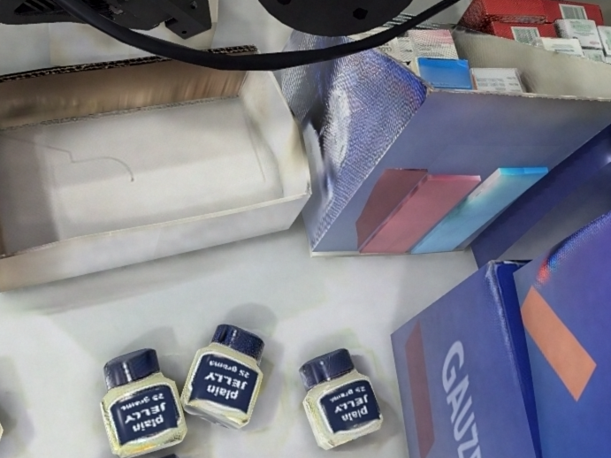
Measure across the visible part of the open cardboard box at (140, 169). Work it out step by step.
True size ≈ 12.4 cm
Endpoints: (122, 60), (155, 259)
Size in the image = √((155 - 122)² + (259 - 60)²) = 202 px
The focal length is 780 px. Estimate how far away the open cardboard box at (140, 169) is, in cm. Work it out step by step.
Depth = focal length × true size / size in the image = 780 × 12.4 / 202 = 47.9 cm
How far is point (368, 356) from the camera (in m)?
0.493
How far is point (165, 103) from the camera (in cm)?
54.2
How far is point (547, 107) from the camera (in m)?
0.360
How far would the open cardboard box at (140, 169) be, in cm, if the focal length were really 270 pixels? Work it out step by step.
Depth = focal length × true size / size in the image = 270 × 12.4 / 202 = 16.6 cm
